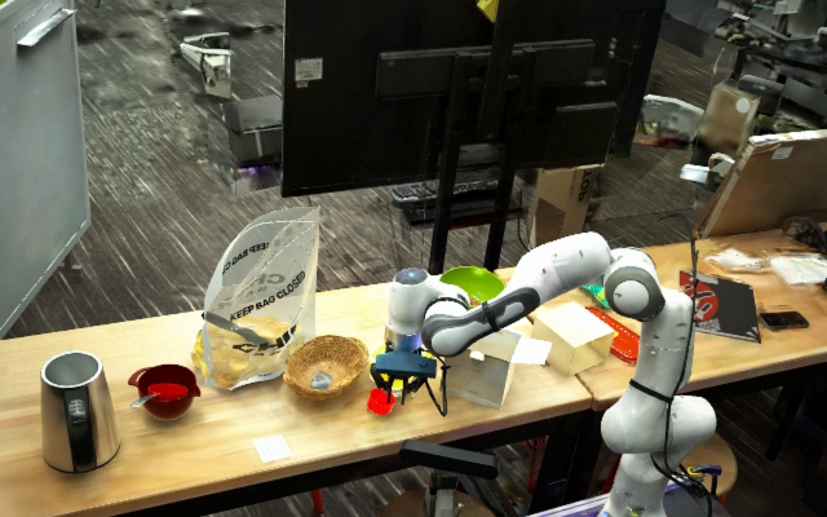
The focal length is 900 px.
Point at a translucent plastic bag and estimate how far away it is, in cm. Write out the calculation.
Location: (244, 301)
Edge pixels: (252, 382), (257, 218)
Size in the image = sqrt((257 - 252)^2 + (382 - 218)^2) = 164 px
Physical size ≈ 39.3 cm
Distance from the camera = focal length * physical size / size in the image = 900 * 39.3 / 164 = 215.7 cm
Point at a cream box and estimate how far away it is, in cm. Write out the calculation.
Location: (566, 322)
Edge pixels: (561, 306), (587, 368)
Size in the image = sqrt((587 - 561)^2 + (368 - 306)^2) = 67 px
Physical size ≈ 17.5 cm
Distance from the camera = focal length * physical size / size in the image = 900 * 17.5 / 67 = 235.1 cm
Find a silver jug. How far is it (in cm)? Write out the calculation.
Location: (71, 414)
Edge pixels: (77, 350), (81, 472)
Size in the image = sqrt((81 - 77)^2 + (472 - 350)^2) = 122 px
Physical size ≈ 24.8 cm
Distance from the camera = focal length * physical size / size in the image = 900 * 24.8 / 122 = 183.0 cm
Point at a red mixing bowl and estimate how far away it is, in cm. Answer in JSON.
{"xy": [171, 371], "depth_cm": 206.3}
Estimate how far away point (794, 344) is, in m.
2.53
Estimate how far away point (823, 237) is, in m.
3.00
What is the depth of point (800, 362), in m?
2.49
